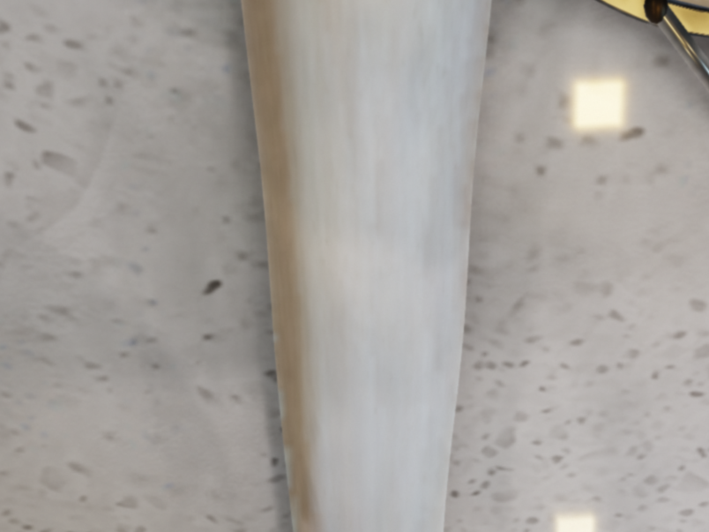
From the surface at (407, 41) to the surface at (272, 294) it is 0.052 m.
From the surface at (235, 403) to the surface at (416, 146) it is 0.089 m.
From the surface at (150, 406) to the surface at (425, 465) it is 0.065 m.
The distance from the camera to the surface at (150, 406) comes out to 0.213 m.
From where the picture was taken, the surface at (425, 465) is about 0.177 m away.
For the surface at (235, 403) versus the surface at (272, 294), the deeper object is the surface at (235, 403).
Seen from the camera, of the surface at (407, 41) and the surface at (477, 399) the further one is the surface at (477, 399).
